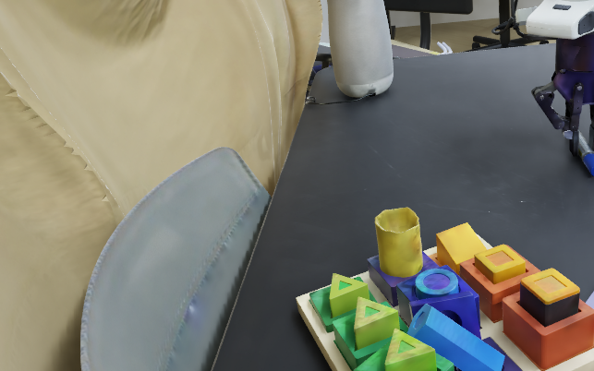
Question: Work out how far the yellow block at column 509, row 265 is from the camera's viewpoint.
Answer: The depth is 563 millimetres.

Question: Which would the camera see as farther away: the surface at column 308, row 185 or the red hollow block at column 548, row 345?
Answer: Looks like the surface at column 308, row 185.

Question: Tell me the distance from the camera to the golden yellow cylinder at column 389, row 227.
Answer: 625 millimetres or so.

Question: How far from the camera would you say the surface at column 180, row 88 is?
Answer: Roughly 1037 millimetres from the viewpoint.

Question: Which is nearer to us in this shot, the surface at column 552, row 247 or the surface at column 512, row 53?
Answer: The surface at column 552, row 247 is closest.

Question: For this image, determine the depth of the surface at column 65, row 245.
Answer: I'd estimate 723 millimetres.

